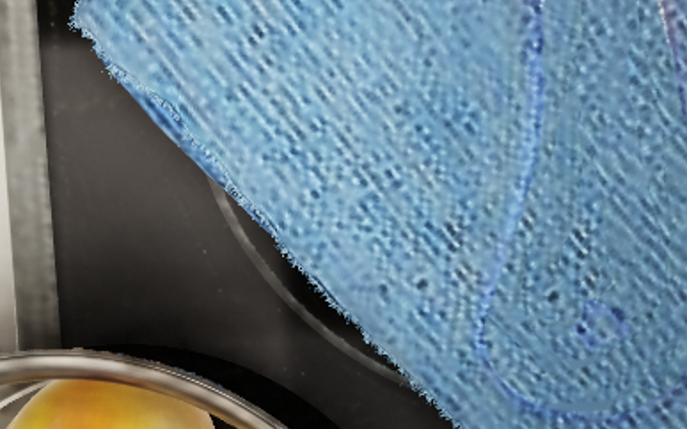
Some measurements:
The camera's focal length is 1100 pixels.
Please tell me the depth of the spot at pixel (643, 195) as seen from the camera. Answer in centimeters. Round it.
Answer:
About 15 centimeters
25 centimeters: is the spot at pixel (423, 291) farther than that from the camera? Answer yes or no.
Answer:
No
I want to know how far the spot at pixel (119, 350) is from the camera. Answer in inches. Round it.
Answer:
About 6 inches
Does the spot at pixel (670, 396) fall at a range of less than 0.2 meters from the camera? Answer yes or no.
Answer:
Yes
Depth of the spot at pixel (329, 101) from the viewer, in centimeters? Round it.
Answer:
About 15 centimeters
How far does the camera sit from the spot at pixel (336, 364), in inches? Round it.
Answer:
About 7 inches
